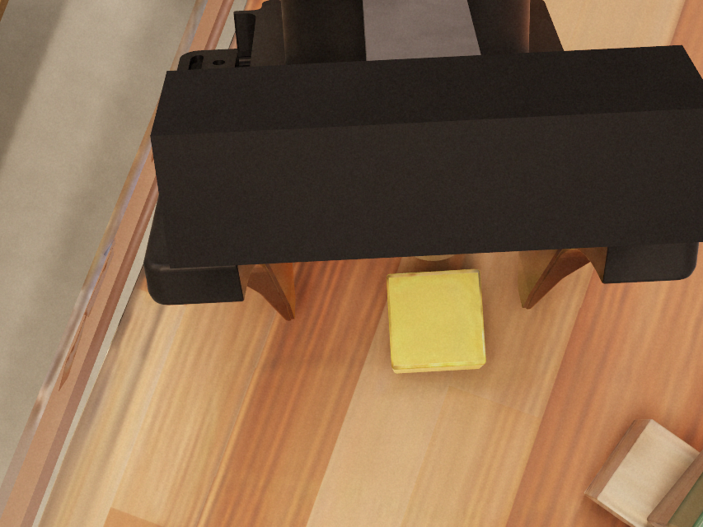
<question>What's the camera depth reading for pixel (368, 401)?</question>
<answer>0.410 meters.</answer>
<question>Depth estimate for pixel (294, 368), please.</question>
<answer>It's about 0.412 meters away.</answer>
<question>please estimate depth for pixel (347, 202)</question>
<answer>That's 0.208 meters.</answer>
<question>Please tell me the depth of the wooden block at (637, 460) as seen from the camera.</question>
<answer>I'd say 0.374 meters.</answer>
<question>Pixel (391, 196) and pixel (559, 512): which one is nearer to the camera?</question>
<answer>Pixel (391, 196) is nearer.</answer>
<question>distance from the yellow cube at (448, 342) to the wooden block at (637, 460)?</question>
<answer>~0.065 meters</answer>
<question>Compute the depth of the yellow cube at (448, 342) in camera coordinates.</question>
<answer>0.381 meters.</answer>
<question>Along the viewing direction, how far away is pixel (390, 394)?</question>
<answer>I'd estimate 0.410 meters.</answer>
